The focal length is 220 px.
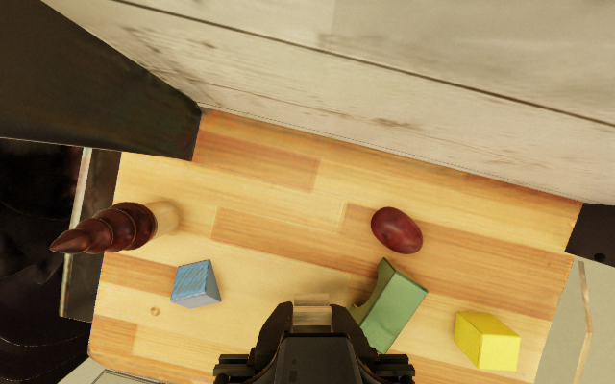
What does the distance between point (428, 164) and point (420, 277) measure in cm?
9.7

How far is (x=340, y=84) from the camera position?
7.8cm

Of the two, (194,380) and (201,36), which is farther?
(194,380)

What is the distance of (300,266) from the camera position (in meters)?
0.19

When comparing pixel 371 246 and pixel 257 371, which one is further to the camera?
pixel 371 246

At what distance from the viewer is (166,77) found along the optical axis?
12.1 cm

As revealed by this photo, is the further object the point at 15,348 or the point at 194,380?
the point at 15,348

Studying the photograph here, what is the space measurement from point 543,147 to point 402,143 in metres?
0.06

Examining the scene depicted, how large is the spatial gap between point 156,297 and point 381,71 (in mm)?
238

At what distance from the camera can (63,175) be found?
0.26 meters

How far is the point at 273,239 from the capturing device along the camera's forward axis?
188 mm

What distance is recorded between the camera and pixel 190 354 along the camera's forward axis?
19.7 cm

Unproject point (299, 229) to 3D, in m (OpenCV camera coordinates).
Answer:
(-0.007, 0.032, 0.188)

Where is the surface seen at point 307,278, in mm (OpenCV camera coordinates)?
(0, 76, 191)

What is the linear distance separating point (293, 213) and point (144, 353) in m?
0.18

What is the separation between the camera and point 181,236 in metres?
0.19

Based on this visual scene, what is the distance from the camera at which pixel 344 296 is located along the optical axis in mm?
192
